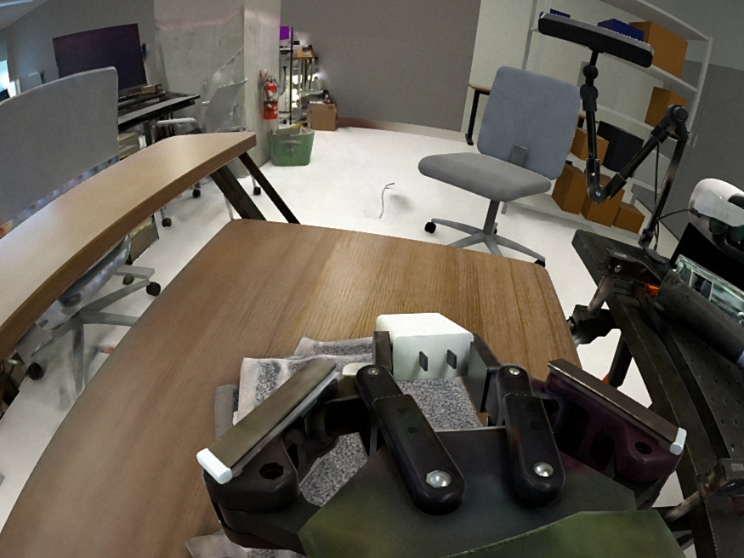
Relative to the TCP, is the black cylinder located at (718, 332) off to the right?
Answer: Yes
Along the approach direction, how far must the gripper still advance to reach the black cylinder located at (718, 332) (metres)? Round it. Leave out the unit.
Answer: 0.07
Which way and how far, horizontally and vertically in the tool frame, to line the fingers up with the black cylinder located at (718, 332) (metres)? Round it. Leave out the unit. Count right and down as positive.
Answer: 0.32, 0.02
